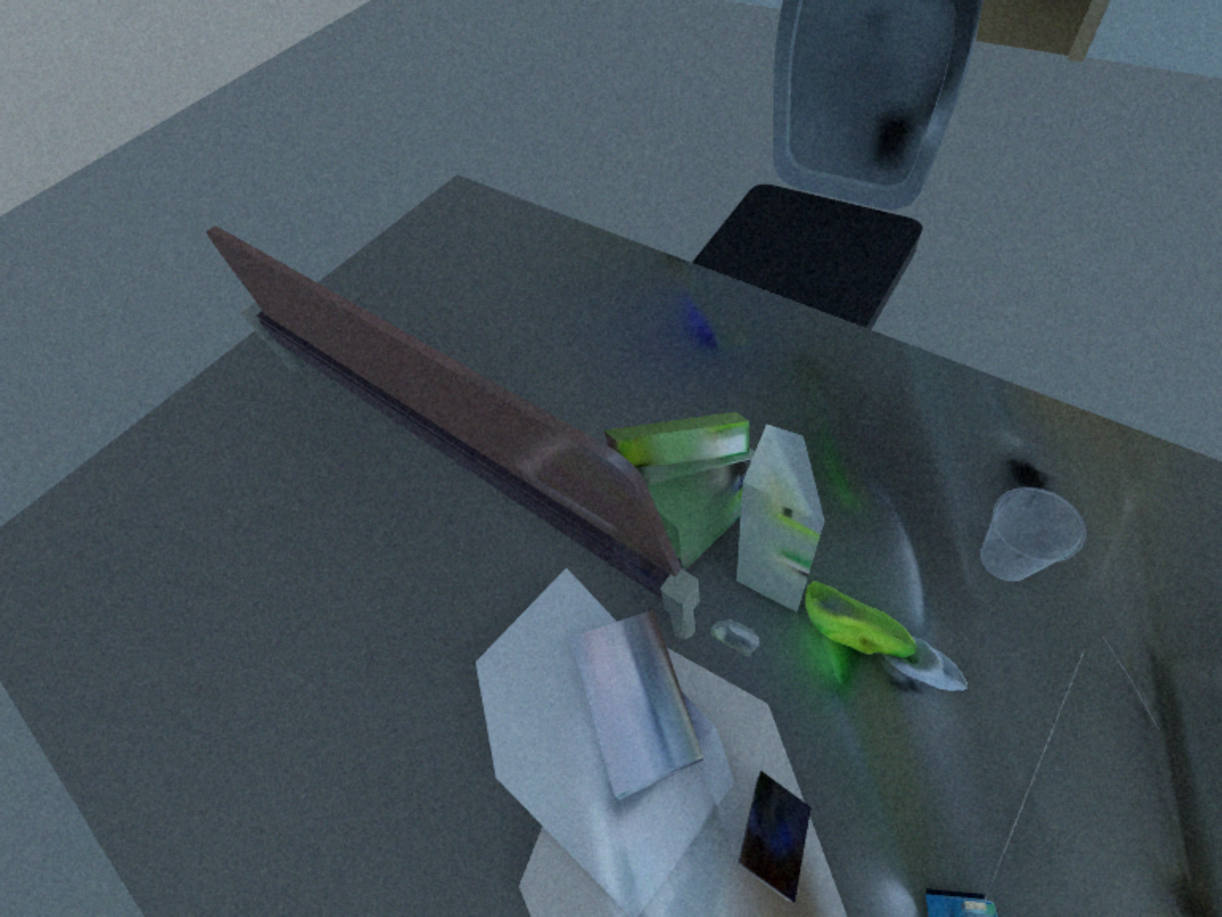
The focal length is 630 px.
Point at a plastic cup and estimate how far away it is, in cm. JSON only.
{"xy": [1041, 535], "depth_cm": 69.1}
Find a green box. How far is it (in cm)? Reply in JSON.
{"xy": [678, 448], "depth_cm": 72.4}
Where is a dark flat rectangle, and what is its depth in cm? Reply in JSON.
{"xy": [786, 822], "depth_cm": 53.7}
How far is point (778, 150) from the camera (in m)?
1.656
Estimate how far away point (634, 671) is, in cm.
60.0
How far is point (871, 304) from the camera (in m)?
1.443
